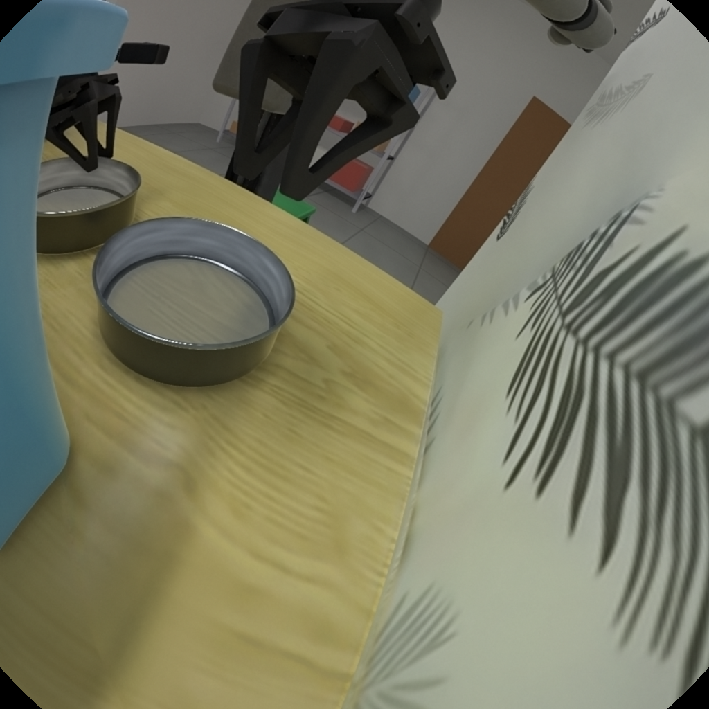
1. Which of pixel 151,248 or pixel 324,88 is the shorter distance from the camera?
pixel 324,88
2. the depth at pixel 317,91? Report lengths in m.
0.101
3. What's the depth to the shallow round container at 205,275? Report lengths in m.
0.255
4. How far does pixel 40,248 sit from the shallow round container at 205,275? Report lengths in m.
0.159
5. Tell me how much more distant pixel 201,367 is than pixel 355,19. Report lengths in m.
0.091
6. what depth is pixel 40,248 at
Report lengths in m.
0.171
7. Distance of pixel 257,289 from the lens? Report lengths in m.
0.273
8. Measure how far pixel 151,248 and pixel 324,88 are from each other. Report lengths in m.
0.206
